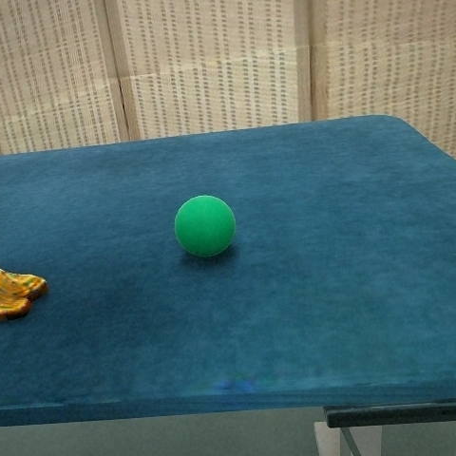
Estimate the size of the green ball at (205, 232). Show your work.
Real size ≈ 6.1 cm
Edges: (205, 195), (205, 256)
Size in the image = 256 - 195 = 61 px
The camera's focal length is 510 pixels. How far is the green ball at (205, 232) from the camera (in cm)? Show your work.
Distance = focal length × real size / size in the image = 510 × 6.1 / 61 = 51.0 cm
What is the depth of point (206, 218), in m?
0.498
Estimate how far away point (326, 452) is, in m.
1.150
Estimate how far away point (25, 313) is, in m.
0.469
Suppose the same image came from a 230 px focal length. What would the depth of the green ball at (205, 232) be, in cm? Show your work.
Distance = focal length × real size / size in the image = 230 × 6.1 / 61 = 23.0 cm
